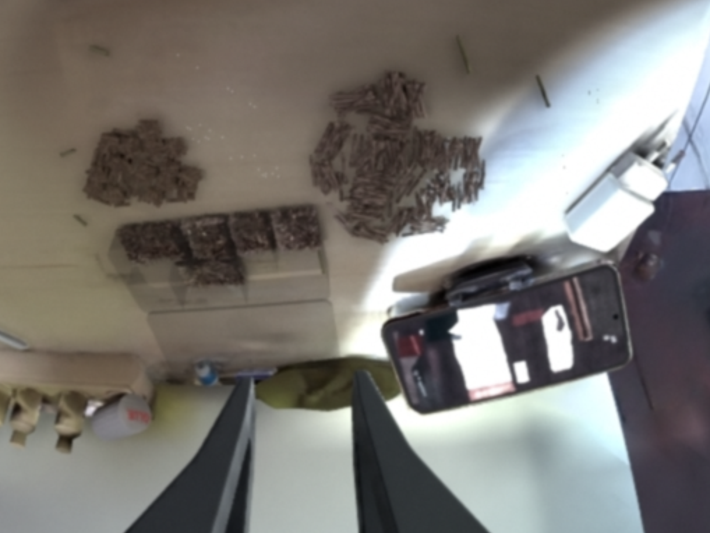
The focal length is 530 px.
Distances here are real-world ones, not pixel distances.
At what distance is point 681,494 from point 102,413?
1.612 feet

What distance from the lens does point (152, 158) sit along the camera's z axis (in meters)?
0.24

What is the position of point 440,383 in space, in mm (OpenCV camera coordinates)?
(58, 78, 349)

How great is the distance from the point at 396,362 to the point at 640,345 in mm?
281

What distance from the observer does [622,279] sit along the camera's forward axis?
522mm

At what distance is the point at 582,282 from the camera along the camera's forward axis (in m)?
0.30

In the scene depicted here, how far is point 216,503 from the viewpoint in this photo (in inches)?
3.34

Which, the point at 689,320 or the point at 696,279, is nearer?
the point at 689,320

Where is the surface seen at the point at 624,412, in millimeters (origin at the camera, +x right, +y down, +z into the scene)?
(241, 132, 422)

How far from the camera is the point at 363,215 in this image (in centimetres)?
28.5

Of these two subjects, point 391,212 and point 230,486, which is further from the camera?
point 391,212

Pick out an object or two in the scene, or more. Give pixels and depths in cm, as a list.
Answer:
- white charger plug (617,193): 26.6 cm
- small bottle (21,420): 37.1 cm
- phone (551,345): 32.3 cm
- clear plastic container (250,328): 33.2 cm

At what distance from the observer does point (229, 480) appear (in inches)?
3.71

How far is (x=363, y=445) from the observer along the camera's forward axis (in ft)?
0.37

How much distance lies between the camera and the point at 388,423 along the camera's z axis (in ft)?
0.35

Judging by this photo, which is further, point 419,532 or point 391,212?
point 391,212

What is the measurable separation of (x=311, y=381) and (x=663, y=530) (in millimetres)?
321

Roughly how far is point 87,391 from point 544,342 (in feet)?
1.16
